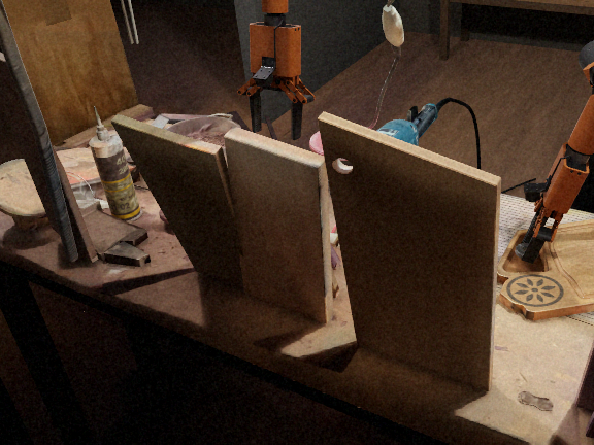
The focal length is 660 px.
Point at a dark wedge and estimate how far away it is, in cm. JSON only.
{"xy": [119, 257], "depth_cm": 125.2}
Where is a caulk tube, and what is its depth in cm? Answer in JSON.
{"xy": [117, 177], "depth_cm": 132.2}
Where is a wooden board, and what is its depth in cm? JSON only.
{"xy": [297, 284], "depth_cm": 104.9}
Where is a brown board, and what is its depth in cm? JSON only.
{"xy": [447, 254], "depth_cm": 81.0}
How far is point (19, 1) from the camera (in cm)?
152.9
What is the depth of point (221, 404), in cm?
209.0
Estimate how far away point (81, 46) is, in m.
1.69
